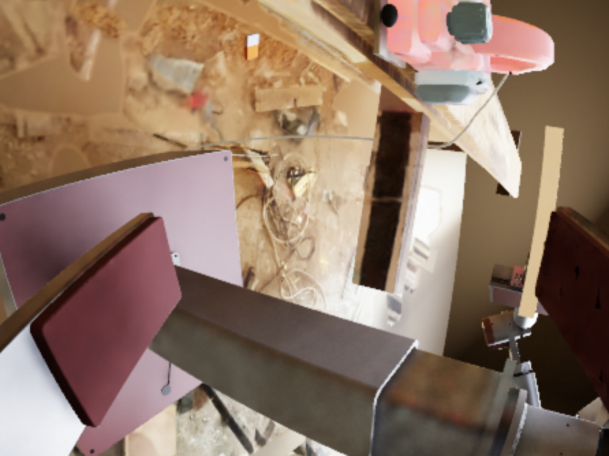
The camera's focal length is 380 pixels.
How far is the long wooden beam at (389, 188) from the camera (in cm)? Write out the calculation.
Real size ≈ 8.0 cm
Opposite edges: (365, 185), (418, 193)
Size in pixels = sqrt((418 - 365)^2 + (193 - 185)^2) = 54 px
Depth = focal length * real size / size in pixels = 380 * 8.0 / 54 = 56.3 cm
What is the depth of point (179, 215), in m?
0.795
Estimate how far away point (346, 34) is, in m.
0.281
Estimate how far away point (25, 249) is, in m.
0.505
